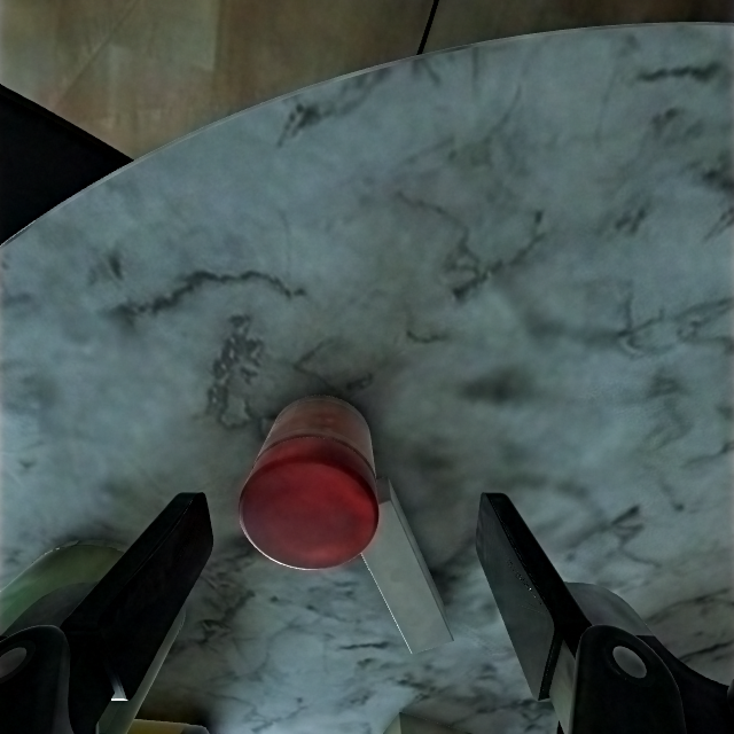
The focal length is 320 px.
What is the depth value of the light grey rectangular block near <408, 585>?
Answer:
Roughly 6.0 in from the viewpoint.
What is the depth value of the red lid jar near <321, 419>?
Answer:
Roughly 4.6 in from the viewpoint.
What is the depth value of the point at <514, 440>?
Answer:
Roughly 6.0 in from the viewpoint.
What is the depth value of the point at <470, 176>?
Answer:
Roughly 4.8 in from the viewpoint.
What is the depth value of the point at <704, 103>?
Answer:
Roughly 4.6 in from the viewpoint.
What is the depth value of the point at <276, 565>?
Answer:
Roughly 6.7 in from the viewpoint.
